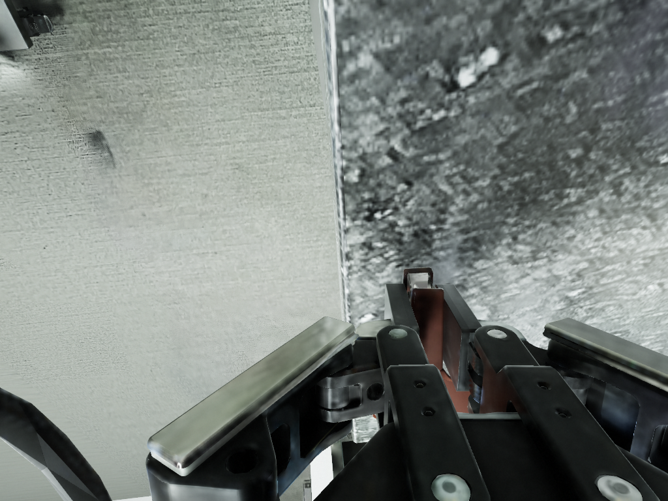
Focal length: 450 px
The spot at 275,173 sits 117.6 centimeters from the camera.
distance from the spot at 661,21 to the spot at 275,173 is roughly 108.9 centimeters
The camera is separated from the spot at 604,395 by 11.7 centimeters.
